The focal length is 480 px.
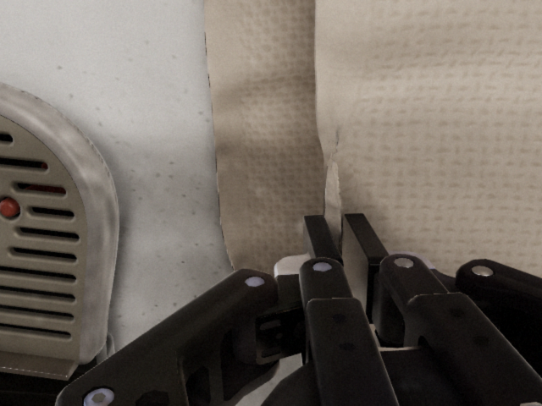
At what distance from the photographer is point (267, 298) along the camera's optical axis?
0.114 m

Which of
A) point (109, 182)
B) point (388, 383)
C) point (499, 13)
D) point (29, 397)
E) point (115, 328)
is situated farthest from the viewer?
point (115, 328)

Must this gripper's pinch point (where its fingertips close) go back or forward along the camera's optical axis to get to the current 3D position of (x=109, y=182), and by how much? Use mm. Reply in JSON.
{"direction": "forward", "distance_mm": 55}

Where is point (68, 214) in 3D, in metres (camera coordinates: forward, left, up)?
(0.263, 0.112, -0.006)

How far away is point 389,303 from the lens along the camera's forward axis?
0.126 meters

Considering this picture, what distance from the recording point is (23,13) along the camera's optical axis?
0.768 feet

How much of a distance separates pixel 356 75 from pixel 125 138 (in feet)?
0.464

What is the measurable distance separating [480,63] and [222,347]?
0.114 metres

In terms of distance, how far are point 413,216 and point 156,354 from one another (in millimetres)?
107

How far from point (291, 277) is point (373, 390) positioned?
5.6 centimetres

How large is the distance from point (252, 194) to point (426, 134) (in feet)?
0.364

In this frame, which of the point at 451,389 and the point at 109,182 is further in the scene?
the point at 109,182

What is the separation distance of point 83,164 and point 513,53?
172 millimetres

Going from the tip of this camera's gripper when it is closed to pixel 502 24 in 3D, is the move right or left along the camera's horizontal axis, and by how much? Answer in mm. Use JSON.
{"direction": "right", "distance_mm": 46}

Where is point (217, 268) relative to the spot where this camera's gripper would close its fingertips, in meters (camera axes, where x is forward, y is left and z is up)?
(0.099, 0.052, -0.024)

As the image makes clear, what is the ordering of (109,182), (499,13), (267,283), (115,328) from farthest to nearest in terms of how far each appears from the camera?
(115,328)
(109,182)
(499,13)
(267,283)

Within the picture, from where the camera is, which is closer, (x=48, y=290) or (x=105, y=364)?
(x=105, y=364)

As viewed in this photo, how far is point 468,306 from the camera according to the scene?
3.89 inches

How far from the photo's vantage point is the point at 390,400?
75 mm

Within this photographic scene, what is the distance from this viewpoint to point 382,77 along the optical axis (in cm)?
15.5

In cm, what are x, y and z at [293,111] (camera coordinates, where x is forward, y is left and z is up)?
(23.5, -1.1, 4.5)

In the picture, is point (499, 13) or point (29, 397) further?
point (29, 397)

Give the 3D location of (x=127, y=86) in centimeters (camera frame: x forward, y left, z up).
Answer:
(24.2, 7.3, 5.9)

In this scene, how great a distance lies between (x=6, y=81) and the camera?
24.6 cm

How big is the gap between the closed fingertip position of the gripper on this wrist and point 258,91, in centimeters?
9.5

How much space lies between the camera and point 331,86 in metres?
0.157

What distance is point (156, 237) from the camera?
0.268 m
